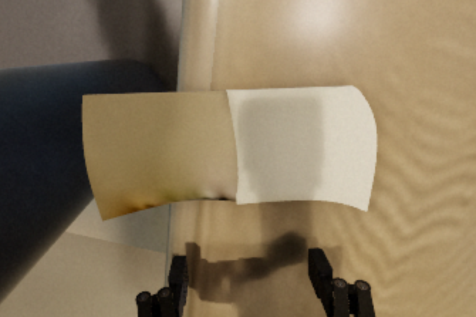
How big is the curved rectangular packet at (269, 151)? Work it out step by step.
True size ≈ 17.2 cm
Endpoints: (85, 158), (376, 147)
Size in pixels = √((376 - 85)² + (158 - 147)²) = 291 px
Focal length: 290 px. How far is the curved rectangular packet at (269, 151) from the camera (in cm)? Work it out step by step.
Distance from the camera = focal length × true size / size in pixels = 290 × 17.2 / 291 = 17.1 cm
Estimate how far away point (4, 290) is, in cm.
17.2
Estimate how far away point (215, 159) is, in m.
0.170
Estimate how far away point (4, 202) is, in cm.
16.2
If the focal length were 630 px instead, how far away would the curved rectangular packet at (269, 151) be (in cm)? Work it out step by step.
Distance from the camera = focal length × true size / size in pixels = 630 × 17.2 / 291 = 37.2 cm
